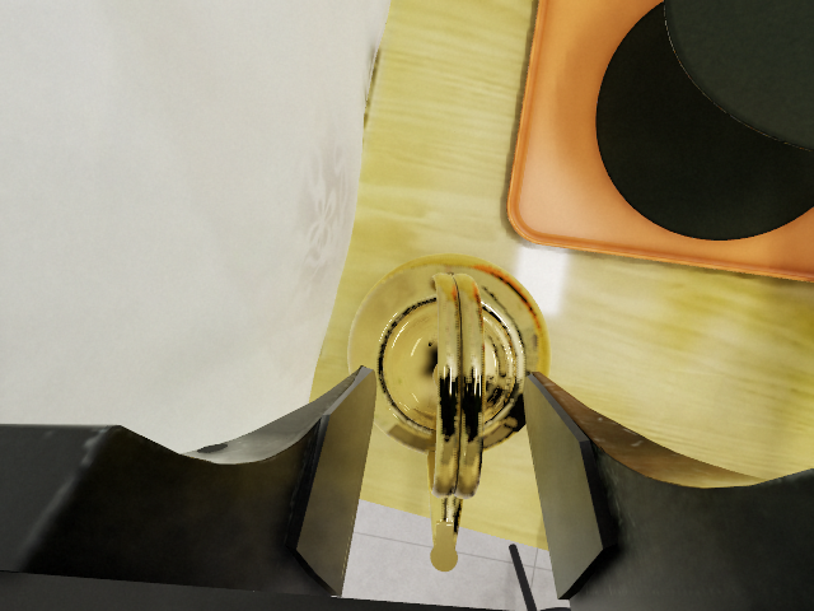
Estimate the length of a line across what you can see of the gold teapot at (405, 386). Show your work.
Actual size ≈ 10.8 cm
Edge pixels: (347, 358), (509, 438)
Size in pixels = √((509 - 347)² + (438 - 358)²) = 181 px
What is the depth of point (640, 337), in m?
0.306
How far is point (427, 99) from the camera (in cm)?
31.2
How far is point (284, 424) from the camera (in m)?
0.094
